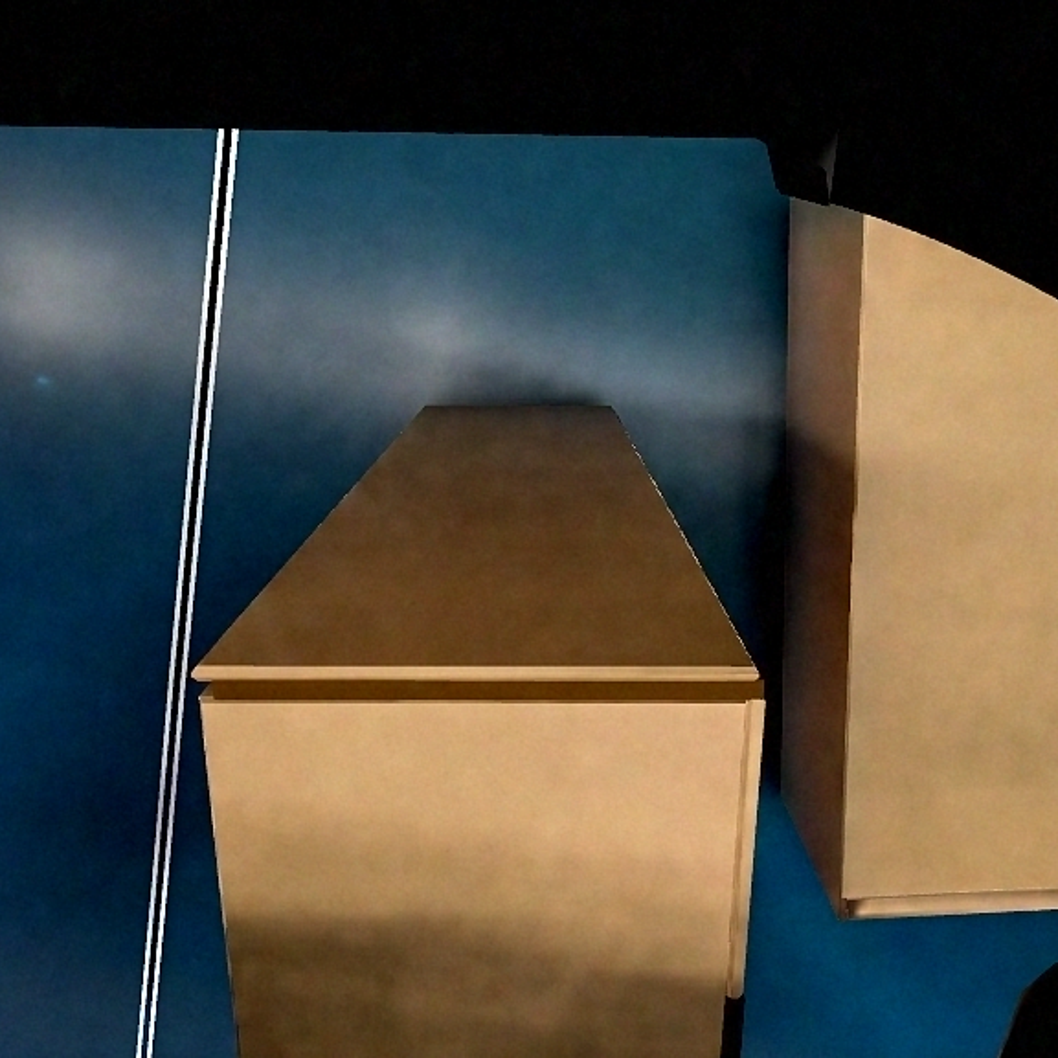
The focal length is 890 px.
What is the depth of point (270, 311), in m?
0.258
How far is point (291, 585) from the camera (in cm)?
11.1
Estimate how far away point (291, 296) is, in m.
0.257
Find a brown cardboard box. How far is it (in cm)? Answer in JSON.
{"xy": [507, 719], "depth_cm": 8.9}
